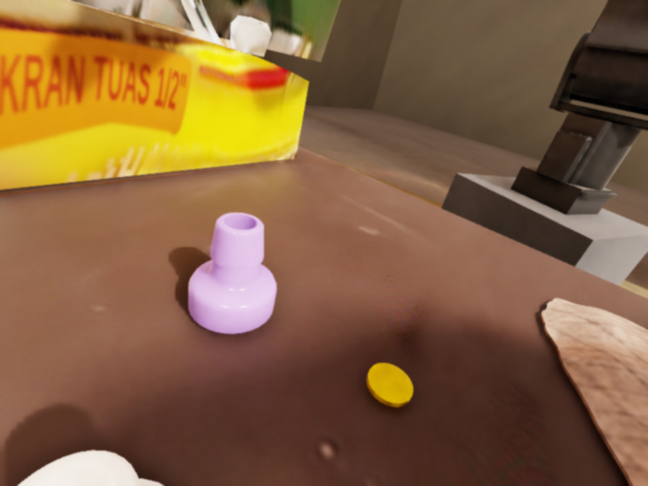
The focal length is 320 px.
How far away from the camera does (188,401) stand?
0.232ft

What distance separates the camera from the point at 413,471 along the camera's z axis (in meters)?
0.068

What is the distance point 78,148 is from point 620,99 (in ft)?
1.204

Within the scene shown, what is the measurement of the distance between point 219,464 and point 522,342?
0.104 meters

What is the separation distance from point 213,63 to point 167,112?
3.1 cm

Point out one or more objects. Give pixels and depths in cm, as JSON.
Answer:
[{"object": "small yellow disc", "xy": [380, 382], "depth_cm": 8.2}]

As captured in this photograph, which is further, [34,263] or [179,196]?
[179,196]

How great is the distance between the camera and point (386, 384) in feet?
0.268

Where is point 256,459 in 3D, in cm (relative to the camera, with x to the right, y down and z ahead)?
(-1.3, 4.3, 6.4)

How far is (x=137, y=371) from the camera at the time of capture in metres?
0.074

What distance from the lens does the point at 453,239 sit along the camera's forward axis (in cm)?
18.2

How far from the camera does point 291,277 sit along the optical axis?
11.8 centimetres

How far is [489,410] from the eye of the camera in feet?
0.282

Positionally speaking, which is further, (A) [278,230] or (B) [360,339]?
(A) [278,230]

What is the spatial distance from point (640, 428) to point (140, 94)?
19.7cm

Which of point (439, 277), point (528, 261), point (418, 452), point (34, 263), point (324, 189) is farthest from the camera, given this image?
point (324, 189)

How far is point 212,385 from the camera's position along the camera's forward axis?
75 mm

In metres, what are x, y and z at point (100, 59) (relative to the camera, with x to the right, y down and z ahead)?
(-0.080, -0.066, 0.116)
